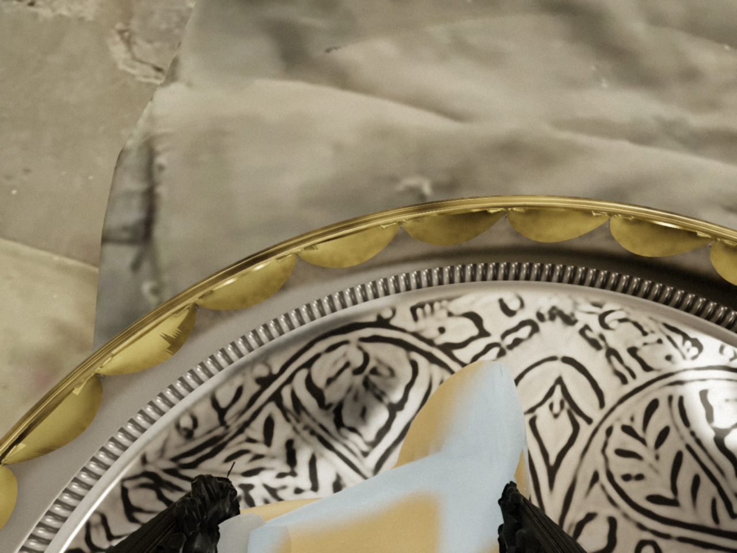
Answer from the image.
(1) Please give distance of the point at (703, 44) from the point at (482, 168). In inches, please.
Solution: ~4.7 inches.
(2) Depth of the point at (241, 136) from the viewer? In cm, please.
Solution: ~17.2 centimetres.
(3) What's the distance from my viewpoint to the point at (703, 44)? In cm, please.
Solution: ~21.6 centimetres.
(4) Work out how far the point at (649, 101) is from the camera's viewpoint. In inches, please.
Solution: ~7.9 inches.
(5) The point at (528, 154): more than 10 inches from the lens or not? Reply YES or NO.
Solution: NO.
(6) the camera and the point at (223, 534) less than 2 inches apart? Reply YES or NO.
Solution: NO.
